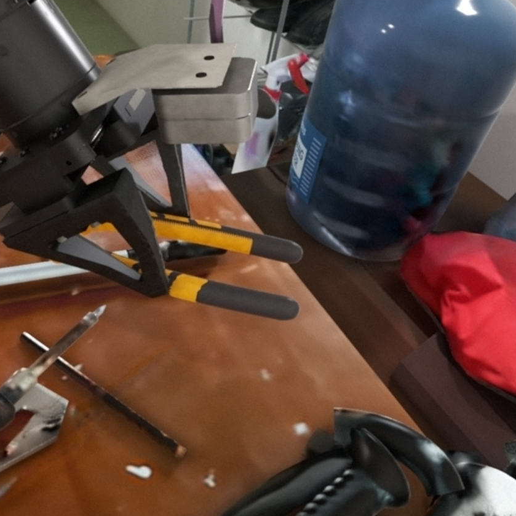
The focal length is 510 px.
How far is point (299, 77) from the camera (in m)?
0.919
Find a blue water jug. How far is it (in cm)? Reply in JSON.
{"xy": [388, 67], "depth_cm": 65.0}
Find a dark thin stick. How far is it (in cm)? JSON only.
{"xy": [68, 368], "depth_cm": 33.9}
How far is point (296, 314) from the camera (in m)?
0.287
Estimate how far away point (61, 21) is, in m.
0.229
